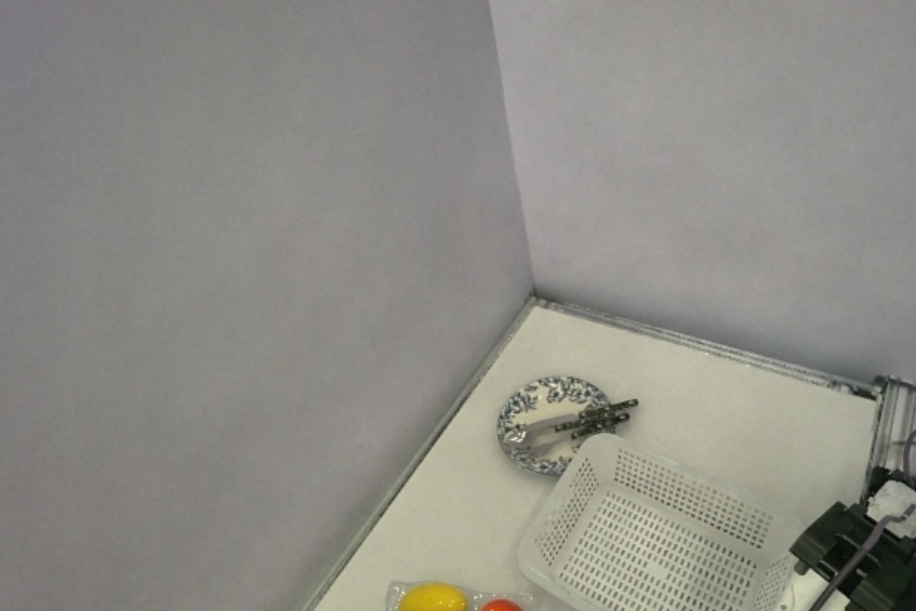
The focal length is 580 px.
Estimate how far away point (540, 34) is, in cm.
91.6
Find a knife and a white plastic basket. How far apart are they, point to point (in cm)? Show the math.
Knife: pixel (615, 405), depth ≈ 106.8 cm
White plastic basket: pixel (605, 476), depth ≈ 98.4 cm
Difference in the image plane ≈ 11.8 cm
Depth difference = 106.8 - 98.4 = 8.4 cm
Distance = √(difference in the image plane² + depth difference²) = √(11.8² + 8.4²) = 14.5 cm
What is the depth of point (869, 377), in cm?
109.7
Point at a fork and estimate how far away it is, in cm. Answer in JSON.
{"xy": [550, 445], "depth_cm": 104.3}
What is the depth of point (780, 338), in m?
1.132
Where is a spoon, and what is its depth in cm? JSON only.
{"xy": [525, 441], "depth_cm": 106.7}
